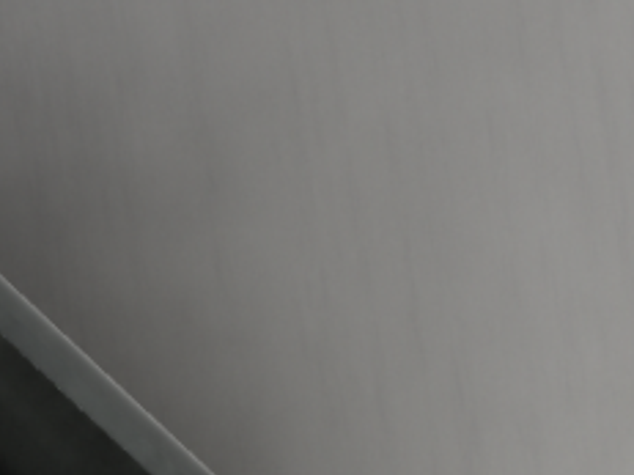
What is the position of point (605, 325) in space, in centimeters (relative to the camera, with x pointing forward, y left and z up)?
(33.3, -6.0, -1.8)

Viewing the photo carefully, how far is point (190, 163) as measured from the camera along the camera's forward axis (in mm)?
348

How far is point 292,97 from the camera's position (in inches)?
13.59

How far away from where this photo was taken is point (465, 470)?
336 mm

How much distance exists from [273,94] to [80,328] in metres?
0.06

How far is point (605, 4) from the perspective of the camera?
335 millimetres

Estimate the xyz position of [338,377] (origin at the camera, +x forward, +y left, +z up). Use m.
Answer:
(0.342, -0.005, -0.030)

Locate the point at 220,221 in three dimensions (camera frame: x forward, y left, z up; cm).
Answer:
(34.7, 2.0, 0.3)

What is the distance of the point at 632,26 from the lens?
33.4cm

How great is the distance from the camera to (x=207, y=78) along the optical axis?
1.143 feet

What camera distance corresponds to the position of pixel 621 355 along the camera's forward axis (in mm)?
332

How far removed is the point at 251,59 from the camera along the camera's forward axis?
0.35m

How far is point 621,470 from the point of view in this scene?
331mm
